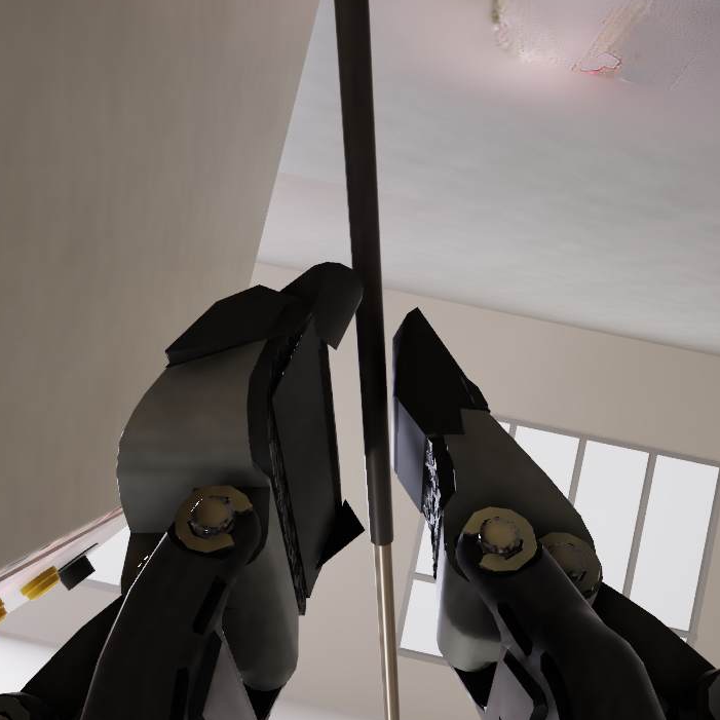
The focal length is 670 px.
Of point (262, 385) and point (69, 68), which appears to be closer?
point (262, 385)

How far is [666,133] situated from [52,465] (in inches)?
70.77

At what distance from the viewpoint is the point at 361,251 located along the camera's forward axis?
0.12 meters

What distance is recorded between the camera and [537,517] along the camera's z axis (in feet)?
0.31

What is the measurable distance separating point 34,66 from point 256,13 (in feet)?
1.13

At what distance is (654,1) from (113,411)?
4.105 feet

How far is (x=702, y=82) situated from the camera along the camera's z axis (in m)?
1.47

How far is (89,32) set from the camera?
0.31 metres

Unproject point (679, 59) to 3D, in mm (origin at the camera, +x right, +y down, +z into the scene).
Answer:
(663, -625, 1399)

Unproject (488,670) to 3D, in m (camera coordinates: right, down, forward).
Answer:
(0.019, 0.047, 0.102)

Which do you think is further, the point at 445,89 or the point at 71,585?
the point at 445,89

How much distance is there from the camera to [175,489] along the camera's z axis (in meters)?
0.09

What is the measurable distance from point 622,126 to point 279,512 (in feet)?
6.30

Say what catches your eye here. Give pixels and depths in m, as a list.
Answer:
- black rod (375, 457): 0.138 m

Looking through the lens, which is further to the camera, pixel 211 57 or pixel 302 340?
pixel 211 57

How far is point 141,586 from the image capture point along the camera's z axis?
0.232 feet

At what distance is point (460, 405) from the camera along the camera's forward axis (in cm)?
10.8

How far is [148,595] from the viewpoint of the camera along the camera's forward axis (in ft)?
0.23
